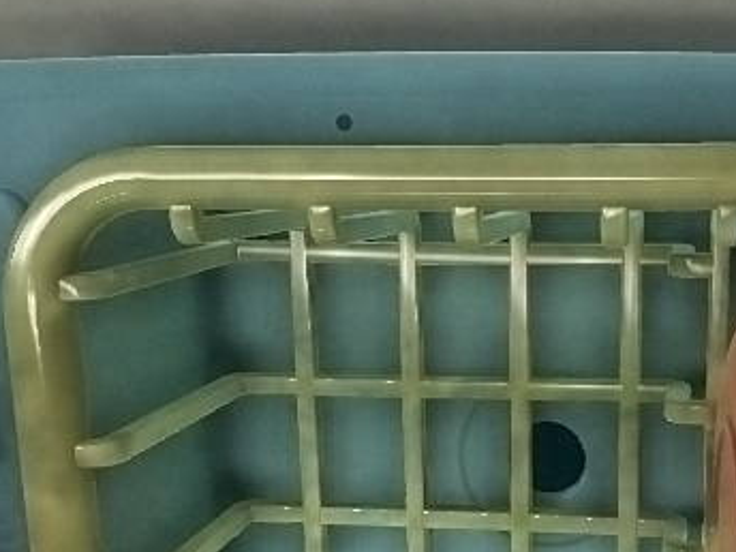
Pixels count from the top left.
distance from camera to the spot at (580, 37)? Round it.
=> approximately 29 cm
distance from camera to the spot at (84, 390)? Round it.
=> approximately 22 cm
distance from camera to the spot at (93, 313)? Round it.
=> approximately 23 cm
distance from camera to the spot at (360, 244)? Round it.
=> approximately 26 cm
